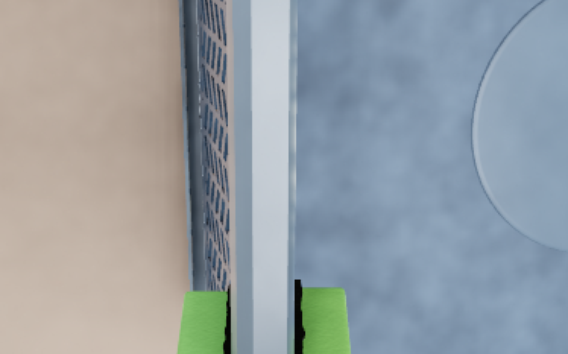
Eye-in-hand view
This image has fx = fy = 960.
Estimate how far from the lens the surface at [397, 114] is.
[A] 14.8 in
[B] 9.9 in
[B]
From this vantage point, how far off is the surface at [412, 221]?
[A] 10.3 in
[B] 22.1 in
[A]
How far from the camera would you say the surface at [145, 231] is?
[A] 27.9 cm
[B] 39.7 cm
[B]
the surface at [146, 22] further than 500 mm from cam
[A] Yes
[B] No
[B]
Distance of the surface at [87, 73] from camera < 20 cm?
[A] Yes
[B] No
[B]
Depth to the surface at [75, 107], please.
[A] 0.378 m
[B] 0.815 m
[A]
